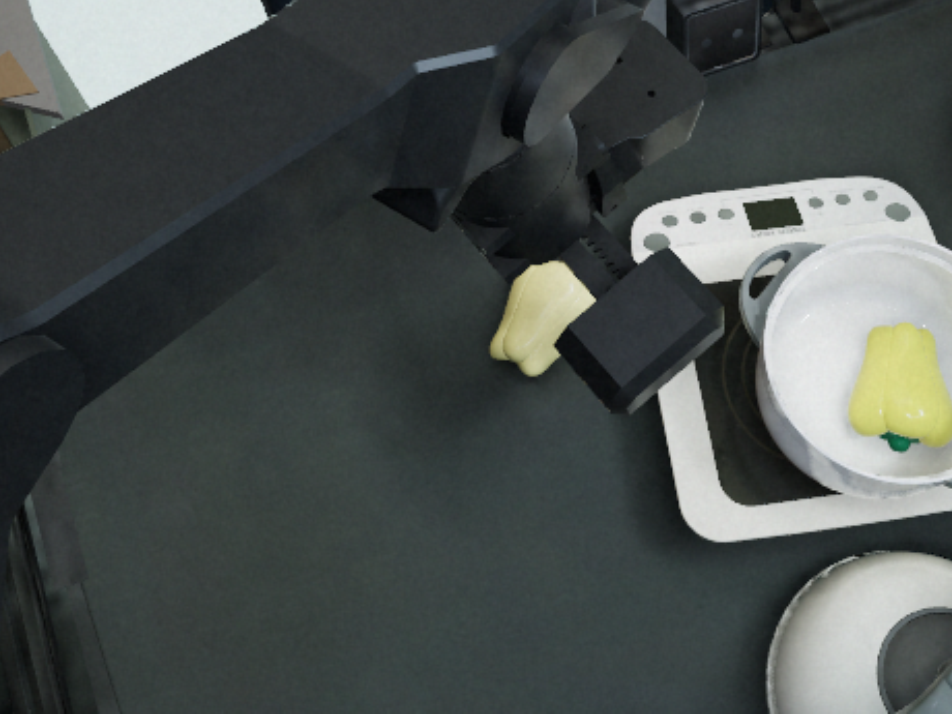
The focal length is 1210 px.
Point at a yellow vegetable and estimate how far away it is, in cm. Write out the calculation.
Location: (921, 408)
Opposite edges: (887, 325), (907, 450)
Size in the image = √((907 − 887)² + (450 − 325)²) = 127 px
Physical size ≈ 6.0 cm
Depth = focal length × physical size / size in the image = 1210 × 6.0 / 127 = 57.2 cm
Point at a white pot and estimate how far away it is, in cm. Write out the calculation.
Location: (814, 317)
Opposite edges: (878, 234), (906, 496)
Size in the image = √((906 − 878)² + (496 − 234)²) = 263 px
Physical size ≈ 12.0 cm
Depth = focal length × physical size / size in the image = 1210 × 12.0 / 263 = 55.2 cm
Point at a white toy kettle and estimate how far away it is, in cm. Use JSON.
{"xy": [847, 615], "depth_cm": 52.0}
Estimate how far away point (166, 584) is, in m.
0.581
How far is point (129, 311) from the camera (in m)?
0.232
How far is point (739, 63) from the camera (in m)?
0.685
